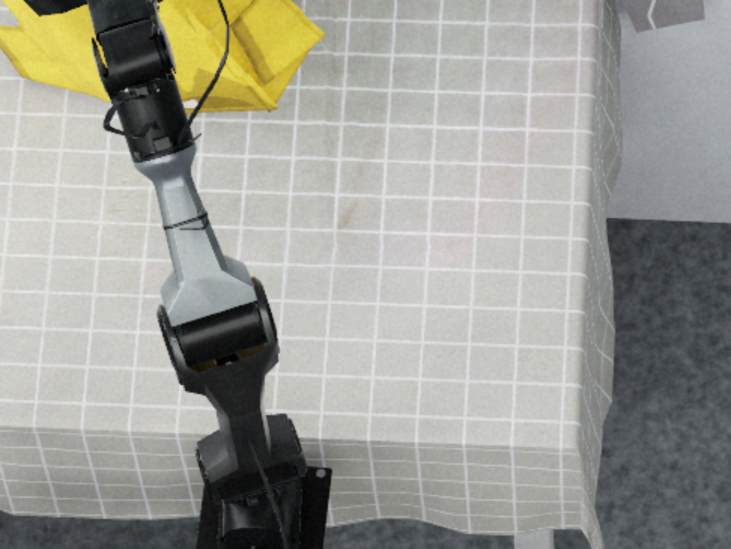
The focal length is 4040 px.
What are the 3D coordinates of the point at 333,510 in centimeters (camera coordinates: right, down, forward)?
(-3.3, 24.2, 414.0)

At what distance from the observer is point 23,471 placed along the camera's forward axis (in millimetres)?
4104

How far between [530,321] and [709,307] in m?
0.83

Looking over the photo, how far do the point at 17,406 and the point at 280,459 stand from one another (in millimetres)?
357

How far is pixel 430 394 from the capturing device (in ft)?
13.11

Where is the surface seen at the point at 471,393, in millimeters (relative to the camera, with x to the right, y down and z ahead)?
(105, 117, 3993)

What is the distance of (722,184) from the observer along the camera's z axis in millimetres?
4746

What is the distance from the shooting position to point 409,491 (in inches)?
161.03

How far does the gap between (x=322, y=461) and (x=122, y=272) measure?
10.90 inches

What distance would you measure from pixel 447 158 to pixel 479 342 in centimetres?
20.2

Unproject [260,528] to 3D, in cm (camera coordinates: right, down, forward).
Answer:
(-10.0, 24.2, 384.7)

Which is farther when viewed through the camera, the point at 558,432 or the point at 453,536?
the point at 453,536

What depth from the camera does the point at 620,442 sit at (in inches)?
187.31

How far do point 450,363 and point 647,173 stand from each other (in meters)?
0.79

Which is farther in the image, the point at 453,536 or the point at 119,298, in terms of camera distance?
the point at 453,536

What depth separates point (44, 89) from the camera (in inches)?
163.15

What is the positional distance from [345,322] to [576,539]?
782 mm

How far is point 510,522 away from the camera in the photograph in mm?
4134

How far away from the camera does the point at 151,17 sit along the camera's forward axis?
350.2cm

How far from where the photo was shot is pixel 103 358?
13.220 feet
